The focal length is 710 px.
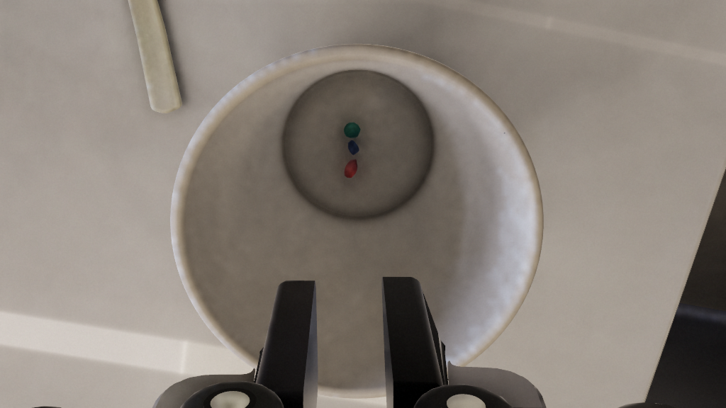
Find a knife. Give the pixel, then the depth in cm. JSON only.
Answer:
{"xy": [162, 100], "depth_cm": 26.7}

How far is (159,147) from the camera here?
0.277m

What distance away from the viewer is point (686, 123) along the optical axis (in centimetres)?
27.5

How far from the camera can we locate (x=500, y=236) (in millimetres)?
187

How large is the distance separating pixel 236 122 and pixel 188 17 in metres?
0.103

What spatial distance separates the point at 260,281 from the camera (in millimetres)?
204

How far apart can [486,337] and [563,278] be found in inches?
5.09

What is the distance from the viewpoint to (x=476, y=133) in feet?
0.621

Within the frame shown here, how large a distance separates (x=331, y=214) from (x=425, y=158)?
0.139 feet

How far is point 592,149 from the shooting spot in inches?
10.93

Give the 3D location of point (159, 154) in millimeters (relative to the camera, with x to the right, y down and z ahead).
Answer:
(-80, -20, 277)

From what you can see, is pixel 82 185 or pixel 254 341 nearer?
pixel 254 341

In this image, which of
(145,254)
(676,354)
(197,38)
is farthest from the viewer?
(676,354)

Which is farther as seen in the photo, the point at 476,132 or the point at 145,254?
the point at 145,254

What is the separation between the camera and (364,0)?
261mm

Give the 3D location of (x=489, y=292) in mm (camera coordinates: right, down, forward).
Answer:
(33, 23, 184)

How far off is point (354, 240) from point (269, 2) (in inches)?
3.68

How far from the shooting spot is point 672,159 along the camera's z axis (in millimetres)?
279
